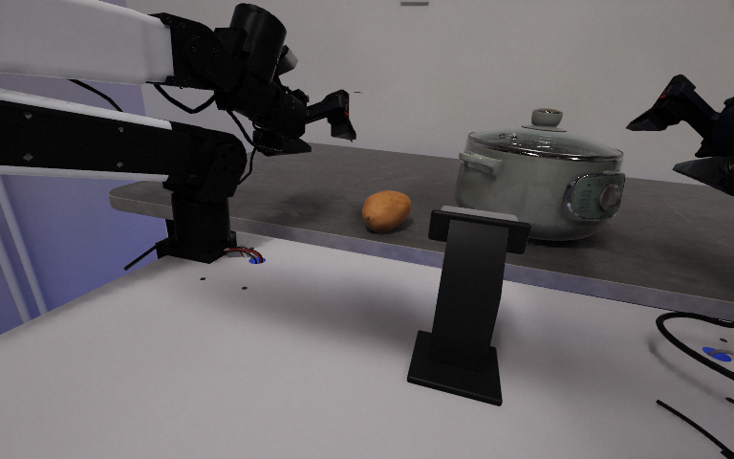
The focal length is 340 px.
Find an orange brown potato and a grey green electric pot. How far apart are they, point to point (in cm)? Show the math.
Orange brown potato: pixel (393, 213), depth: about 52.2 cm
Grey green electric pot: pixel (584, 202), depth: about 48.0 cm
Difference across the image: about 26.4 cm
Depth difference = 52.2 - 48.0 = 4.2 cm
Straight-line distance = sqrt(difference across the image^2 + depth difference^2) = sqrt(26.4^2 + 4.2^2) = 26.7 cm
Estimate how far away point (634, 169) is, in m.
1.056
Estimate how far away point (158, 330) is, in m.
0.285
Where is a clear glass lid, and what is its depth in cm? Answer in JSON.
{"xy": [548, 120], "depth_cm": 54.7}
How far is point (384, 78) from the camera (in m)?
1.150
